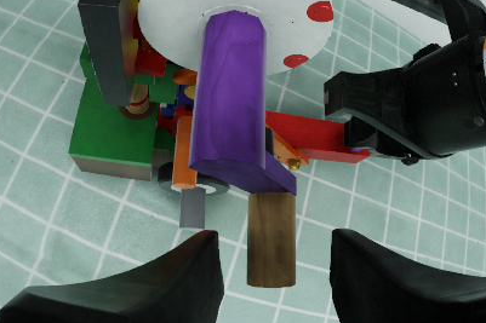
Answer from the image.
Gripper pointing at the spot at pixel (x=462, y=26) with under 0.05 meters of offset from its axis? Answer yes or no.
no

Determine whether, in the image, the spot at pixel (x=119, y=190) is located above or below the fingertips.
above

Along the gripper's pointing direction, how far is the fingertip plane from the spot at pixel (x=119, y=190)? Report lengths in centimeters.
~11.8 centimeters

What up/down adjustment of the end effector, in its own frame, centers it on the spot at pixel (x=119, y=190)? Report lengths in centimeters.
1.4 centimeters down

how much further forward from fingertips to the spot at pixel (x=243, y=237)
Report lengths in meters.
~0.135 meters

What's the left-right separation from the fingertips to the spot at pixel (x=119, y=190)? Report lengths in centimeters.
11.4 centimeters to the left

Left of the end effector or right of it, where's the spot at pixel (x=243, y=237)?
left

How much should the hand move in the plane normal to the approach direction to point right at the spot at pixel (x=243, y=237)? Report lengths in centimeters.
2.1 centimeters to the left; 5.6 centimeters down

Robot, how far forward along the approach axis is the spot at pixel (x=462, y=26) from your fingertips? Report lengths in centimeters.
~4.6 centimeters

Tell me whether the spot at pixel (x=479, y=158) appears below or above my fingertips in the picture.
above

